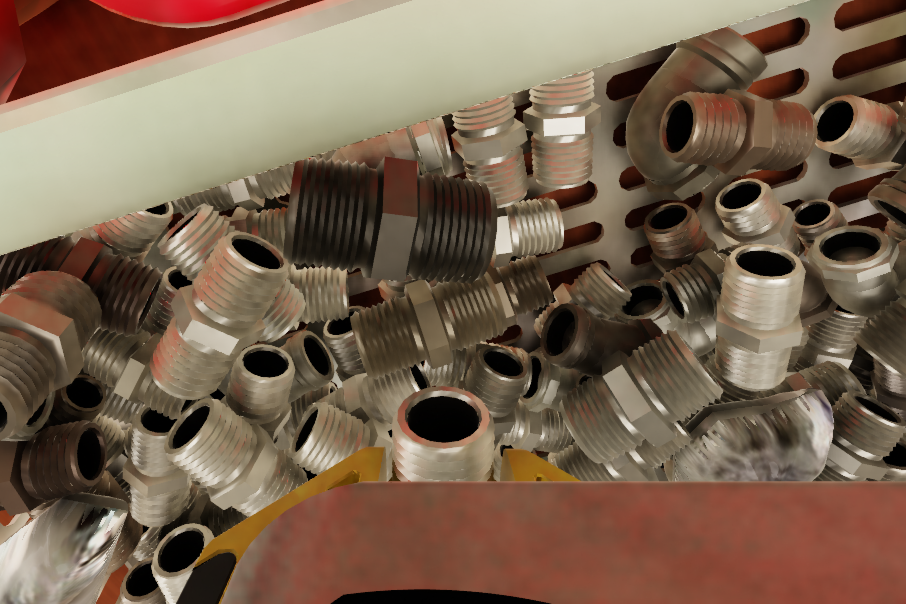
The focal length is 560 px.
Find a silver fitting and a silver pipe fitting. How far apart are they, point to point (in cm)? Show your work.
Silver fitting: pixel (560, 156), depth ~ 17.3 cm
Silver pipe fitting: pixel (751, 296), depth ~ 15.4 cm
Difference across the image ~ 6.3 cm
Depth difference = 17.3 - 15.4 = 1.9 cm
Straight-line distance = sqrt(difference across the image**2 + depth difference**2) = sqrt(6.3**2 + 1.9**2) = 6.6 cm
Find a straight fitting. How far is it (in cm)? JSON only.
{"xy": [48, 324], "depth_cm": 12.6}
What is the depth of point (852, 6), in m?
0.191
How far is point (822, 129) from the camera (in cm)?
19.4
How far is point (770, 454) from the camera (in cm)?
17.1
